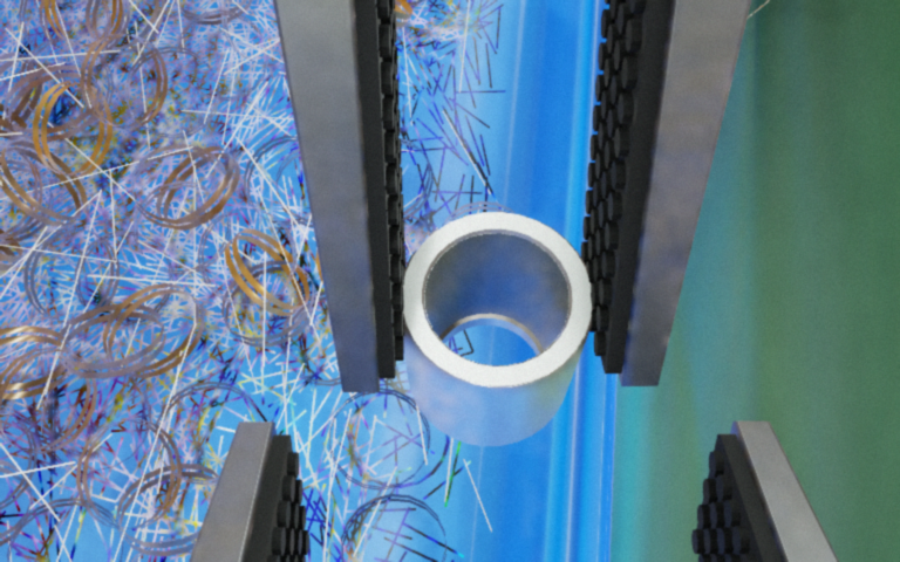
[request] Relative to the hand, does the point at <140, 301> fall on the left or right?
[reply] Left
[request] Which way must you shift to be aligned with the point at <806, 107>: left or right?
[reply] Right
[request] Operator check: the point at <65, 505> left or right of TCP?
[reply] Left
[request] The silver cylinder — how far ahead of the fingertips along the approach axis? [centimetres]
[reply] About 2.3 cm
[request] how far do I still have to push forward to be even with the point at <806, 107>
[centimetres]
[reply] About 19.3 cm
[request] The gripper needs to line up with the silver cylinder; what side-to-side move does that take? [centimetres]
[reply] Left: 0.6 cm
